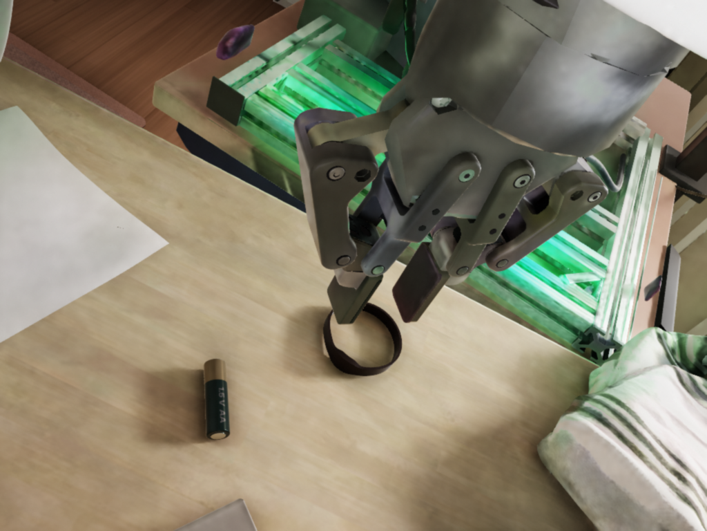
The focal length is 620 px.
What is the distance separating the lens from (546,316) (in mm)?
641

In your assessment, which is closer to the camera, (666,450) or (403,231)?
(403,231)

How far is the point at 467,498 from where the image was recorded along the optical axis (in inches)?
16.25

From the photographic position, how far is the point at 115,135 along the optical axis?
0.50 metres

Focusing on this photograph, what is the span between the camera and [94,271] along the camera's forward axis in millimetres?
416

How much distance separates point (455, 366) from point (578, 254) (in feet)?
0.93

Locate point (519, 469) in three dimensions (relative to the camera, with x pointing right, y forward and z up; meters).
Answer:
(0.119, 0.442, -0.146)

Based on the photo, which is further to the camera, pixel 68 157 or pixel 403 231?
pixel 68 157

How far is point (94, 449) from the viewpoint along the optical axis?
0.35 meters

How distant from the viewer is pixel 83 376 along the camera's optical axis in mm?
370

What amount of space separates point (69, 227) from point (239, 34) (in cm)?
35.3

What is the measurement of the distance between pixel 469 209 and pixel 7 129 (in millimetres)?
382

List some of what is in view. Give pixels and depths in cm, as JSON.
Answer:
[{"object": "battery", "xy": [214, 415], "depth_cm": 37.0}, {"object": "black ring", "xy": [352, 368], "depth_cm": 43.2}]

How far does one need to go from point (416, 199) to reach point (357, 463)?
0.749 feet

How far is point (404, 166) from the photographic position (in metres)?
0.21

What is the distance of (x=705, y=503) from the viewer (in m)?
0.41

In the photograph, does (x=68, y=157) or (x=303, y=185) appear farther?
(x=68, y=157)

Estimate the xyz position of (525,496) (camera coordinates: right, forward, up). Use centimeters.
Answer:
(11.9, 43.0, -16.0)
